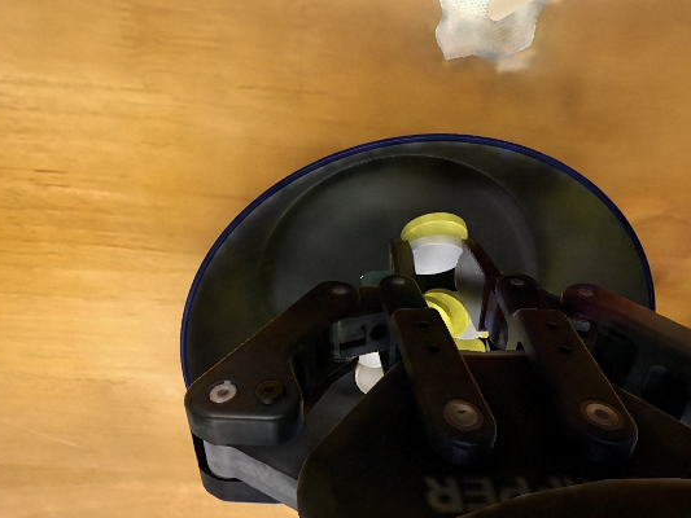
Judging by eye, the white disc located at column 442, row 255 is 16.5 centimetres from the camera.
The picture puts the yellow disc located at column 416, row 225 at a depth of 15.5 centimetres.
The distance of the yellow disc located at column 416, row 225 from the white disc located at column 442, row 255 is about 2.0 centimetres.
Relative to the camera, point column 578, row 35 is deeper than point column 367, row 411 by 7.9 centimetres.
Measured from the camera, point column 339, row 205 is 18.6 centimetres away.
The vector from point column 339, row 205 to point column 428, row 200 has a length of 4.1 centimetres.
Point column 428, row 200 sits 18.5 centimetres from the camera.
